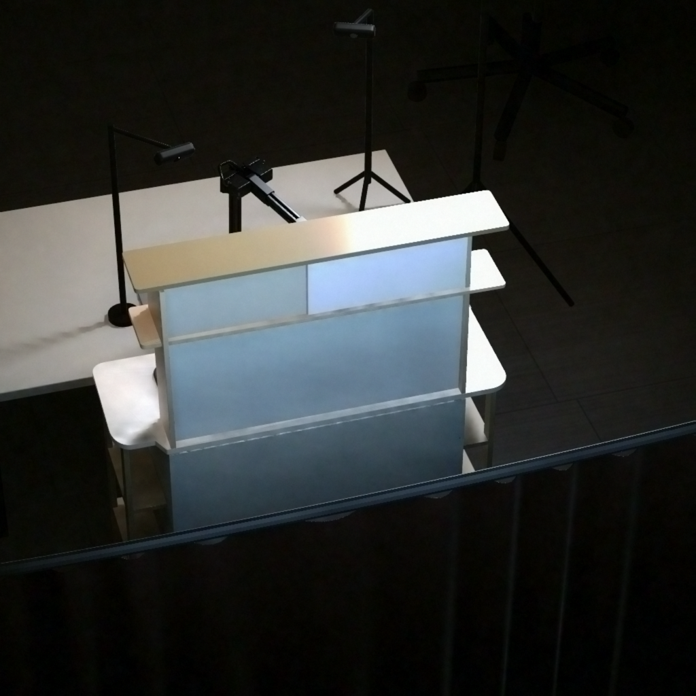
[INFO] real distance pixel (248, 490) to pixel (251, 254): 1.8 feet
[INFO] far object pixel (498, 477) vs pixel (289, 113): pixel (289, 113)
[INFO] pixel (251, 254) depth from viewpoint: 13.8 feet
[INFO] pixel (248, 490) depth value: 14.7 feet
[INFO] pixel (88, 350) → pixel (498, 477) length: 4.7 feet
